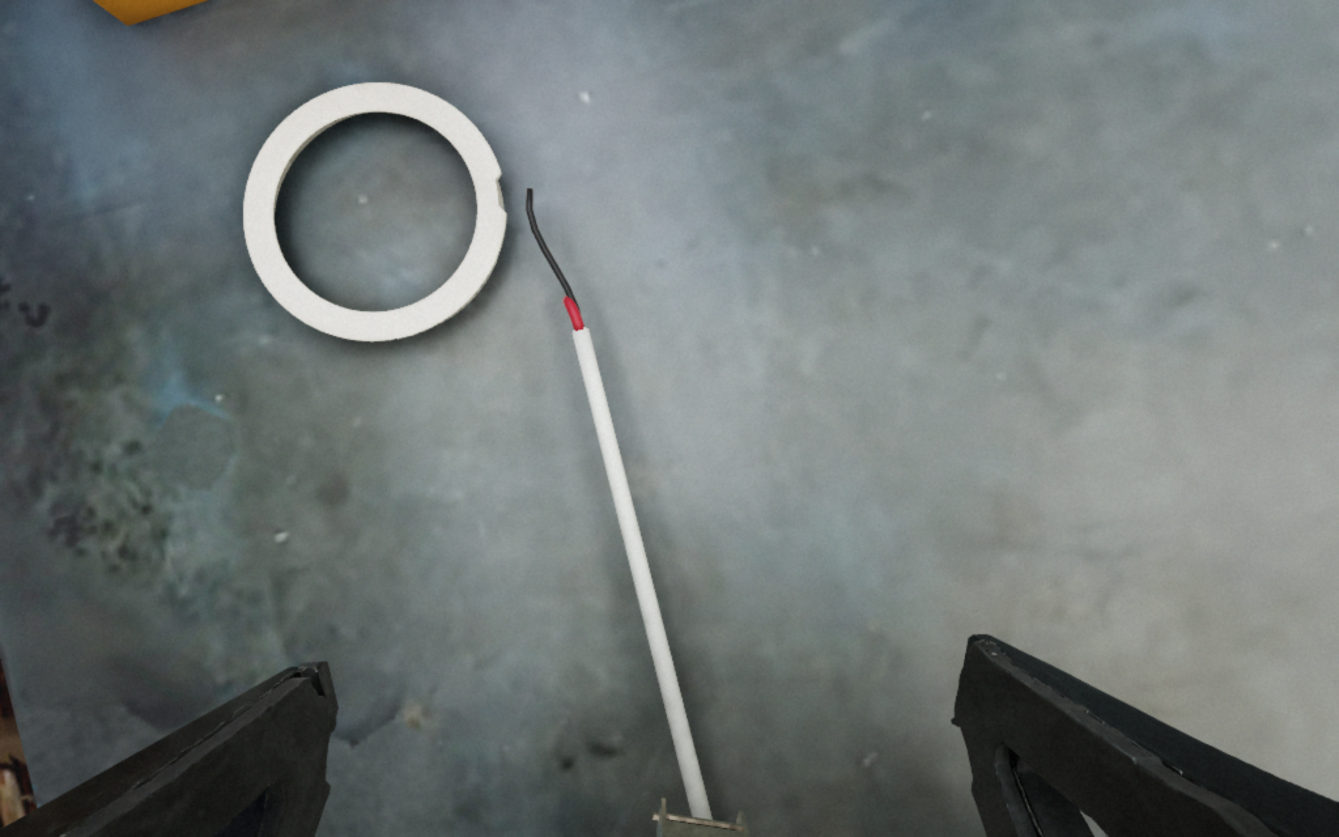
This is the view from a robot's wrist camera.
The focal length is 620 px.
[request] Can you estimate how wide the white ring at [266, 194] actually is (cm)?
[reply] 8.5 cm
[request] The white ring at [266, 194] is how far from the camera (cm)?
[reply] 20.3 cm
